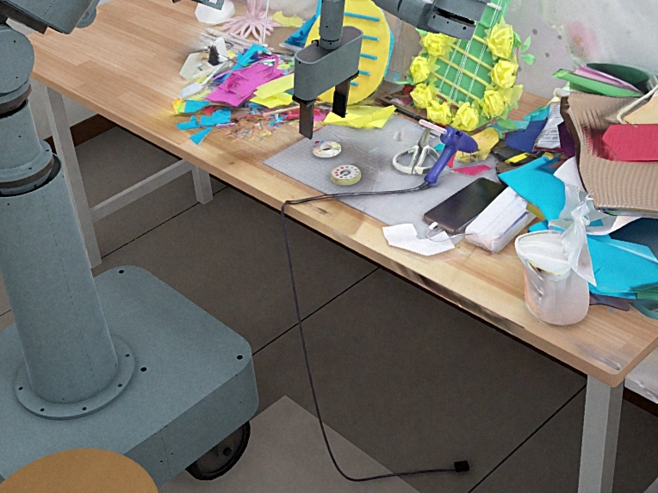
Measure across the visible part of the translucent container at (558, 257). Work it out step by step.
True span ~ 9.7 cm
Opposite edges: (519, 256), (589, 253)
Apparent span = sqrt((589 - 519)**2 + (256 - 253)**2) = 70 px
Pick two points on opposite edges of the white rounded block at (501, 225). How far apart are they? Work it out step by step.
True span ~ 6.9 cm
Opposite edges: (485, 209), (513, 237)
Apparent span = sqrt((513 - 485)**2 + (237 - 209)**2) = 40 px
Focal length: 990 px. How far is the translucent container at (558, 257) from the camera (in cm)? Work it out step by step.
Depth = focal length * true span / apparent span = 990 * 9.7 / 70 = 137.2 cm
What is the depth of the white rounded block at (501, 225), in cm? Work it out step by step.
Depth = focal length * true span / apparent span = 990 * 6.9 / 40 = 170.8 cm
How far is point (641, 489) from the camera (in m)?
2.062
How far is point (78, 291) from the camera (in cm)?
188.0
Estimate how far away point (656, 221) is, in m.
1.567
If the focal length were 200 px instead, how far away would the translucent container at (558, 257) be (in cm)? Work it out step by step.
Depth = focal length * true span / apparent span = 200 * 9.7 / 70 = 27.7 cm
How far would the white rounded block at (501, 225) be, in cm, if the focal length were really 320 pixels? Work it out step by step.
Depth = focal length * true span / apparent span = 320 * 6.9 / 40 = 55.2 cm
